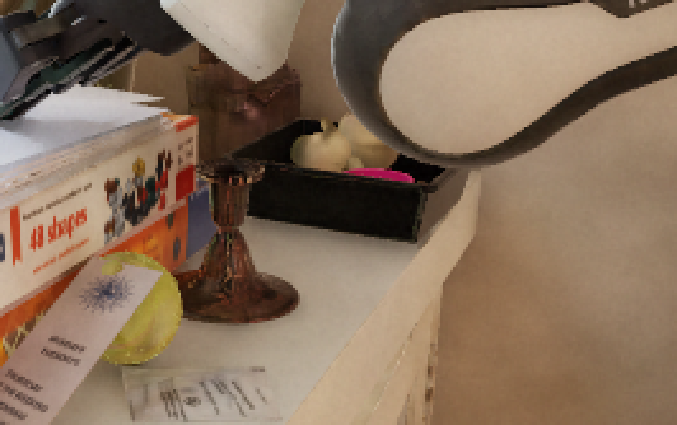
Depth of the candle holder near (250, 291) minus depth of the bookmark near (100, 314)? Reply in plain English.

14.3 cm.

How much distance separates the camera from the small flat packet near (222, 403)? Reply in plain English.

Maybe 62.1 cm.

Who is nearer to the camera, the point at (54, 179) or the point at (502, 146)? Reply in plain English.

The point at (502, 146) is closest.

